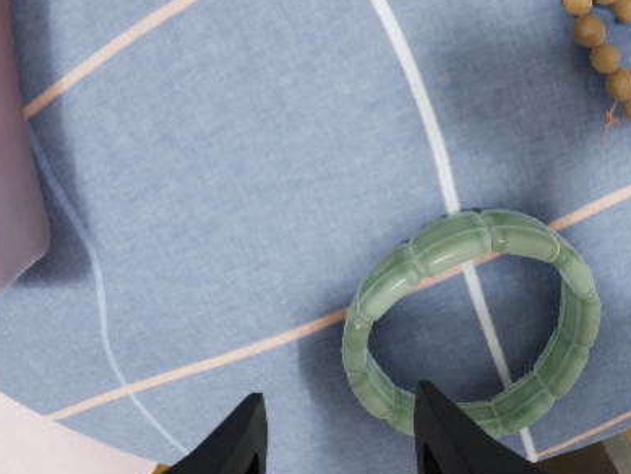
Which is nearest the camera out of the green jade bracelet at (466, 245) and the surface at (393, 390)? the green jade bracelet at (466, 245)
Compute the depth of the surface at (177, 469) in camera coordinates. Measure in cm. 7.0 centimetres
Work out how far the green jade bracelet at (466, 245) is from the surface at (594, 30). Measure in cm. 5.9 centimetres
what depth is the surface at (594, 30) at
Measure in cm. 8.9 centimetres
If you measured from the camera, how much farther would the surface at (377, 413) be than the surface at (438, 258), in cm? 2.0 centimetres
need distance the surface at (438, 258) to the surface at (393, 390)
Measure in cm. 4.9 centimetres
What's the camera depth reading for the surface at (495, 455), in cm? 6.7 centimetres
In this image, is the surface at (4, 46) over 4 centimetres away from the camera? yep
